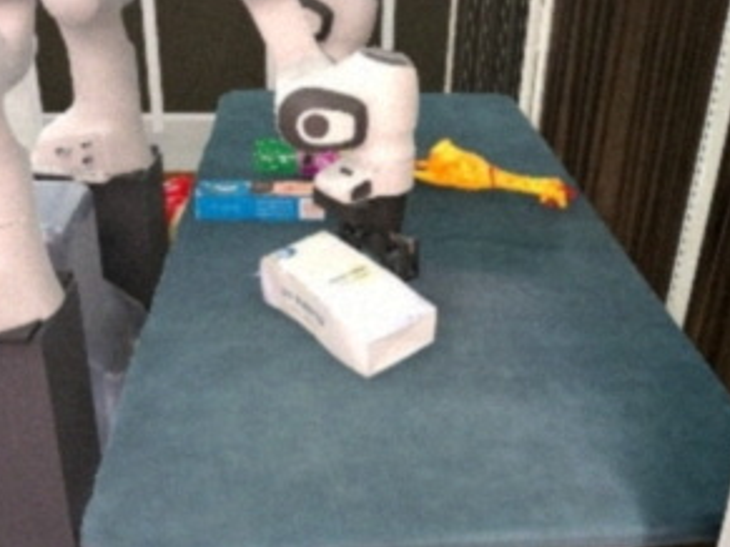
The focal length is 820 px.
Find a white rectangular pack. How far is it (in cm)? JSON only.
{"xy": [347, 302], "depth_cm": 101.9}
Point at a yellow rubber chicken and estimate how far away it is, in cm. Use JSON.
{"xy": [445, 161], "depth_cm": 150.7}
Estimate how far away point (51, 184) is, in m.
1.376
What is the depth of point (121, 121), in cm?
146.6
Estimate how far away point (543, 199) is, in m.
1.478
